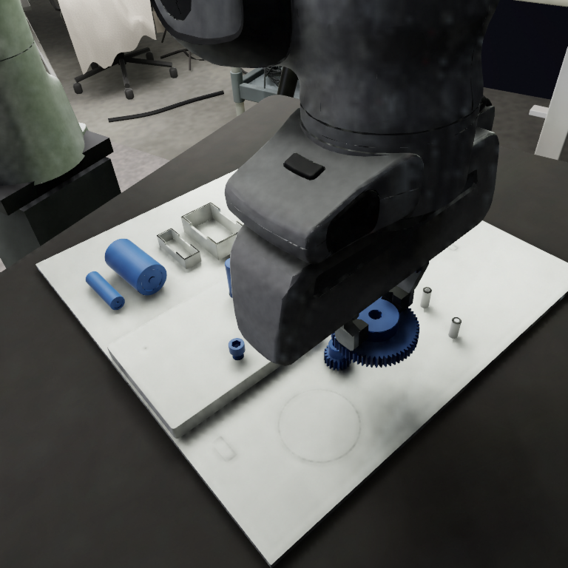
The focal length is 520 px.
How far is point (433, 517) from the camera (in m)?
0.340
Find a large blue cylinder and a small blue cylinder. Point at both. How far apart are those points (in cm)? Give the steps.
Large blue cylinder: at (123, 265), depth ≈ 48.7 cm
Small blue cylinder: at (117, 302), depth ≈ 47.9 cm
Difference in the image plane ≈ 3.4 cm
Depth difference = 48.7 - 47.9 = 0.8 cm
Total distance = √(difference in the image plane² + depth difference²) = √(3.4² + 0.8²) = 3.5 cm
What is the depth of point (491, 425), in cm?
38.6
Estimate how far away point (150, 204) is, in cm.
62.0
